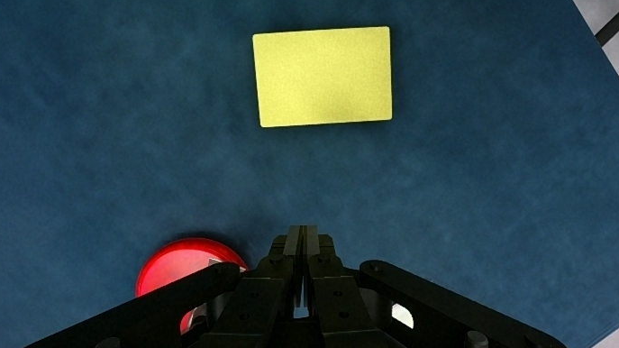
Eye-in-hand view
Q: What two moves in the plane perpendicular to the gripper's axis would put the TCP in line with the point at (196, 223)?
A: Left: 4 inches / down: 1 inch.
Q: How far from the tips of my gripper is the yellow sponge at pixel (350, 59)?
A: 5 inches.
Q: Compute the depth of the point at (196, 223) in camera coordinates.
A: 10 inches.
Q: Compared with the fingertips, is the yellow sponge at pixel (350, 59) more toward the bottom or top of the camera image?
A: The yellow sponge at pixel (350, 59) is closer to the top edge than the fingertips.
